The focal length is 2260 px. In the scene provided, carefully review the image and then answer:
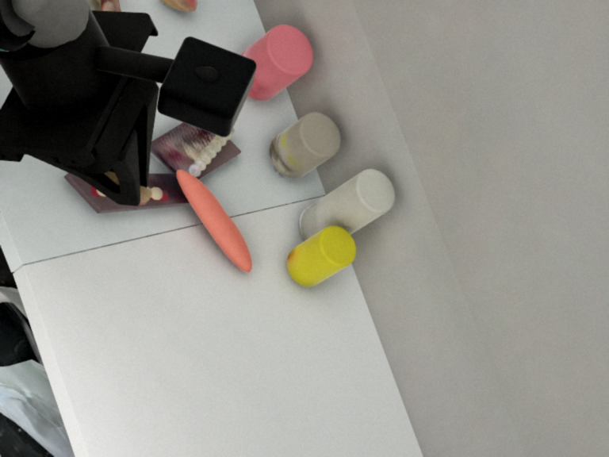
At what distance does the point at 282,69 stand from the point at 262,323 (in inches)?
6.47

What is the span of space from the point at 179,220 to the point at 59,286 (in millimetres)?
103

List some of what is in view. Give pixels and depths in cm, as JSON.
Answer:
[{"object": "yellow pot", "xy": [308, 262], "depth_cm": 143.6}, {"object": "white bottle", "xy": [353, 209], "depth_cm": 142.6}, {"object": "pink tub", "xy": [282, 47], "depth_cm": 145.9}, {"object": "grey-beige pot", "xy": [304, 134], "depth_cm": 145.0}]

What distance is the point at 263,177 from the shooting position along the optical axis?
147.3cm

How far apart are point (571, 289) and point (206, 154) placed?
25.9 cm

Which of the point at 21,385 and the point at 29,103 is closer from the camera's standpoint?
the point at 29,103

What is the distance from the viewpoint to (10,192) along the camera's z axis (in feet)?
4.477

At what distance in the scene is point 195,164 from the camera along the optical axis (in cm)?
143.5

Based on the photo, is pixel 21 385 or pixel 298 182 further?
pixel 21 385

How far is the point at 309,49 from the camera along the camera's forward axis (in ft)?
4.825

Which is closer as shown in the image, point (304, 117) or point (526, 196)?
point (526, 196)

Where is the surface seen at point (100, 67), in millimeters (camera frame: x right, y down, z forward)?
(-110, -86, 1214)

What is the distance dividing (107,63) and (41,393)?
0.440 m

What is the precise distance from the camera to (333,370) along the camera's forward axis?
1449 millimetres

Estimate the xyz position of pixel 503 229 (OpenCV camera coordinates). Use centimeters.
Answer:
(12.0, 0.1, 136.7)

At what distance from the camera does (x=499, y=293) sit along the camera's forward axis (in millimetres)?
1379

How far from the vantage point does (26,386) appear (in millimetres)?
1586

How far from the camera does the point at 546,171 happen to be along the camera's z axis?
52.32 inches
